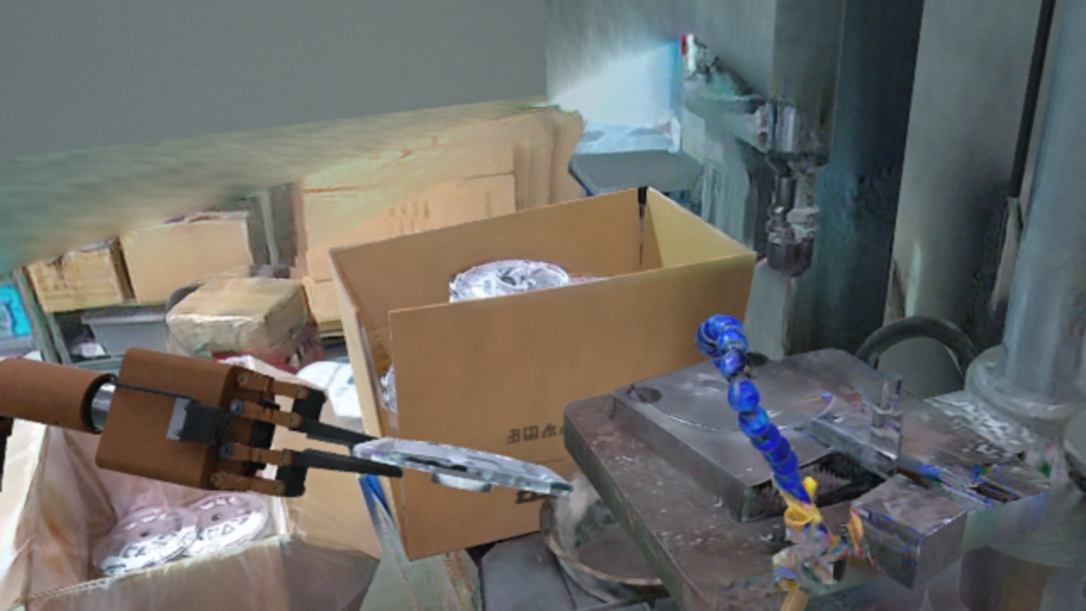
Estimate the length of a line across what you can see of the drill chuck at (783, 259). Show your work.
Physical size ~ 2.8 cm
Edge pixels: (766, 259), (812, 259)
Size in the image = 812 - 766 = 46 px
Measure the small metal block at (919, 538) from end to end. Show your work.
Physical size ~ 6.7 cm
Edge pixels: (852, 500), (956, 560)
Size in the image = sqrt((956 - 852)**2 + (560 - 500)**2) = 120 px
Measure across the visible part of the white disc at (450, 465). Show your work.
Physical size ~ 13.4 cm
Edge pixels: (354, 446), (573, 490)
Size in the image = sqrt((573 - 354)**2 + (490 - 446)**2) = 223 px
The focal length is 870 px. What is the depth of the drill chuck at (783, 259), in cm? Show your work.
Depth = focal length * physical size / size in the image = 870 * 2.8 / 46 = 53.0 cm
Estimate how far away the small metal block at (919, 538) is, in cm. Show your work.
Depth = focal length * physical size / size in the image = 870 * 6.7 / 120 = 48.6 cm
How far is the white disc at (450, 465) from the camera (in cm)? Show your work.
Depth = focal length * physical size / size in the image = 870 * 13.4 / 223 = 52.3 cm
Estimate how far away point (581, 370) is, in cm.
99.0
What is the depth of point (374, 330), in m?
1.197
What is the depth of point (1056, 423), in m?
0.637
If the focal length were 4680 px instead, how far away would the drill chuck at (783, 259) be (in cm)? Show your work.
Depth = focal length * physical size / size in the image = 4680 * 2.8 / 46 = 284.9 cm
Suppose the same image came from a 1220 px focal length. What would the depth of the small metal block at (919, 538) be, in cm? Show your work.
Depth = focal length * physical size / size in the image = 1220 * 6.7 / 120 = 68.1 cm
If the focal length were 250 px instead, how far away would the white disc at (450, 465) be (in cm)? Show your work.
Depth = focal length * physical size / size in the image = 250 * 13.4 / 223 = 15.0 cm
